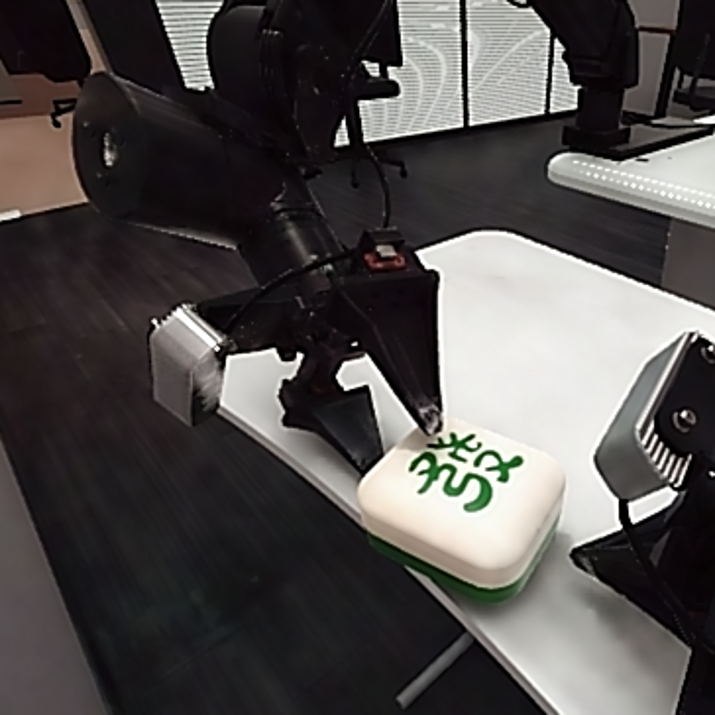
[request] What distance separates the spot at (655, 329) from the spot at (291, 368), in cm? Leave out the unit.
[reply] 35.7
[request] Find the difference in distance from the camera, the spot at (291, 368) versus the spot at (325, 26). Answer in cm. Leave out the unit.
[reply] 13.7
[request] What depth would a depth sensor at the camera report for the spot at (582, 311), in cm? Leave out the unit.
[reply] 48.6
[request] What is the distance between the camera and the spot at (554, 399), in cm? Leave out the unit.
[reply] 37.1
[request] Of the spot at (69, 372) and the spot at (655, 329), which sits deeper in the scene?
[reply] spot at (69, 372)
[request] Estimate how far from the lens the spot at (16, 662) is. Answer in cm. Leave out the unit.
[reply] 72.3
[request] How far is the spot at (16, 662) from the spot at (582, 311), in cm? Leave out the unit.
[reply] 83.9
